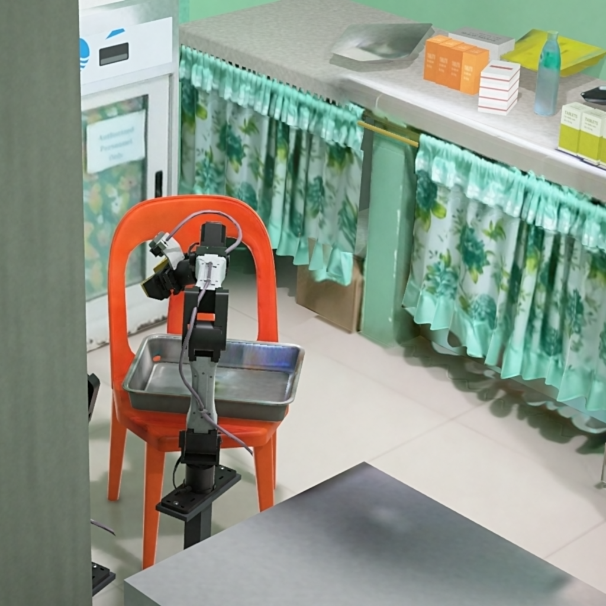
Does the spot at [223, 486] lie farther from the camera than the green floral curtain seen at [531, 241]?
nope
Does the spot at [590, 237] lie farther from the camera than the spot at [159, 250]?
yep
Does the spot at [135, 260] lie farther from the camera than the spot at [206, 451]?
yep
